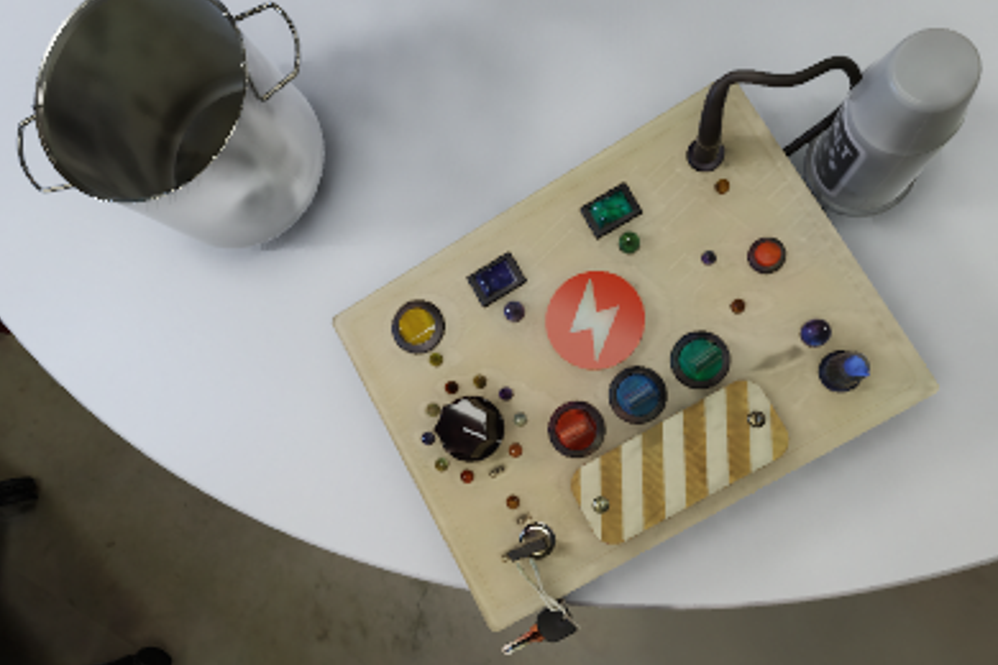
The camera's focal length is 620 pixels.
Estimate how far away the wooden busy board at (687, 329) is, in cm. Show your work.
True size ≈ 19.4 cm
Edge pixels: (420, 495), (839, 236)
Apparent size = √((839 - 420)² + (495 - 236)²) = 493 px
Depth = focal length · true size / apparent size = 620 · 19.4 / 493 = 24.4 cm
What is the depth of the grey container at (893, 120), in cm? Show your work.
True size ≈ 3.8 cm
Edge pixels: (852, 87), (936, 155)
Apparent size = √((936 - 852)² + (155 - 87)²) = 108 px
Depth = focal length · true size / apparent size = 620 · 3.8 / 108 = 21.8 cm
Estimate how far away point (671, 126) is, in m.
0.25
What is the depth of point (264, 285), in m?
0.31
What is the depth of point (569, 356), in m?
0.25
